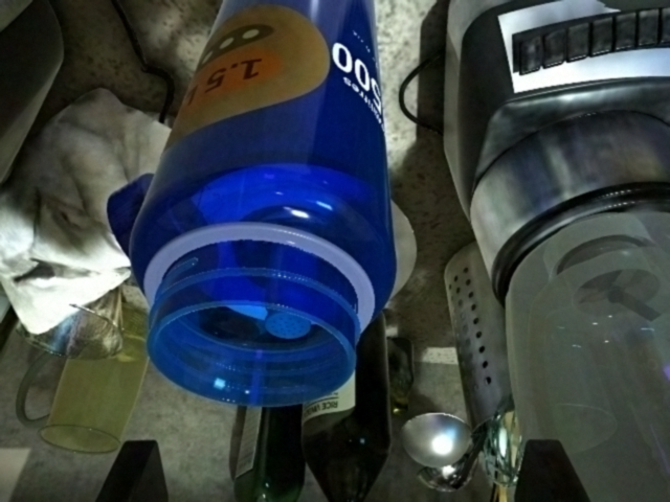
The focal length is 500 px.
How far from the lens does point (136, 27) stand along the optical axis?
0.36m

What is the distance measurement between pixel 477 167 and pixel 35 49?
293 millimetres

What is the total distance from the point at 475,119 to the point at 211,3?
0.644 feet

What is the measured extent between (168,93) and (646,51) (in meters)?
0.31

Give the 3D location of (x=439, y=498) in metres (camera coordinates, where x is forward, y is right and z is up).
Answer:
(0.588, 0.122, -0.290)

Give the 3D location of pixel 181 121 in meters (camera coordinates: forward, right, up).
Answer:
(0.179, -0.055, 0.046)

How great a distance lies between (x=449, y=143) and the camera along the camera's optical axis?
1.254ft

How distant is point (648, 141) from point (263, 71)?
0.21 metres

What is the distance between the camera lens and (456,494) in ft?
1.95

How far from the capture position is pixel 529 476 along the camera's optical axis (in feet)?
0.36

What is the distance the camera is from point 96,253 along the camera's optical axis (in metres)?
0.41

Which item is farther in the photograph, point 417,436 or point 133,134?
point 417,436

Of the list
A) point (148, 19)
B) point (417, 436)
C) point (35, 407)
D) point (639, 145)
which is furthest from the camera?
point (35, 407)

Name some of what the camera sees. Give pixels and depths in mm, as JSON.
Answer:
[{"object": "whisk", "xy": [512, 478], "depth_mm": 358}, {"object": "blue water bottle", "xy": [303, 253], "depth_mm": 146}, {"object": "black power cord", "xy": [132, 33], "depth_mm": 344}, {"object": "steel ladle", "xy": [426, 441], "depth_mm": 410}, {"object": "glass jug", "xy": [77, 426], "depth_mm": 509}]

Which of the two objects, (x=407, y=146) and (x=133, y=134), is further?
(x=407, y=146)

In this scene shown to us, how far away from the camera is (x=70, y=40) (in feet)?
1.20

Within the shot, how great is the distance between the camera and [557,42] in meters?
0.28

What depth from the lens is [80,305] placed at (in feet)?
1.59
